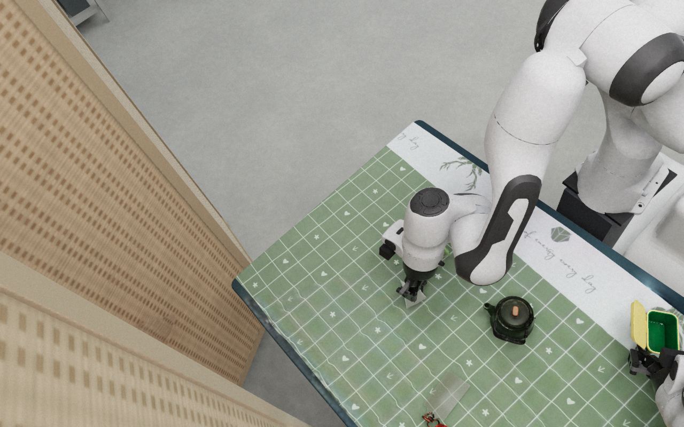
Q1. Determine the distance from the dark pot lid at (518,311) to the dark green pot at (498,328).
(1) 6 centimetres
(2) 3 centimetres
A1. (1)

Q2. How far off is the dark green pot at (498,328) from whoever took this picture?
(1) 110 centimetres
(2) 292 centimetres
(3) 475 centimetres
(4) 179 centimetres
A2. (1)

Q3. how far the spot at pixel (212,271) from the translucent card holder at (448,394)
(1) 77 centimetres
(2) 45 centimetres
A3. (1)

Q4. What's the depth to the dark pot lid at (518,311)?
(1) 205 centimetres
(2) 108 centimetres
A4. (2)

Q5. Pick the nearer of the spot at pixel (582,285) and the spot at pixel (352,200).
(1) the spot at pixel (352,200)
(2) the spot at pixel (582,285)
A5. (2)

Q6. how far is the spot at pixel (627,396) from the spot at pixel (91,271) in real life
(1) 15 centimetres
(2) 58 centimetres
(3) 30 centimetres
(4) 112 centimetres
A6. (4)

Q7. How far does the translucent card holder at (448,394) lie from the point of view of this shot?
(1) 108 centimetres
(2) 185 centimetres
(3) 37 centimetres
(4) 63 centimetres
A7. (1)

